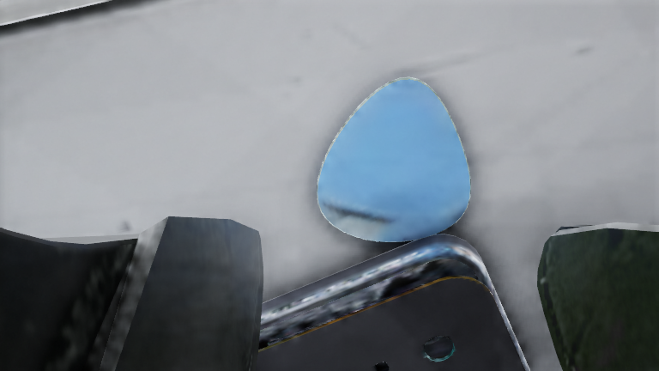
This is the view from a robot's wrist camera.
camera range to the surface at (576, 145) (cm) ... 12.5
the blue plastic pick located at (423, 189) distance from viewpoint (cm) ... 12.6
range to the surface at (453, 306) (cm) ... 12.7
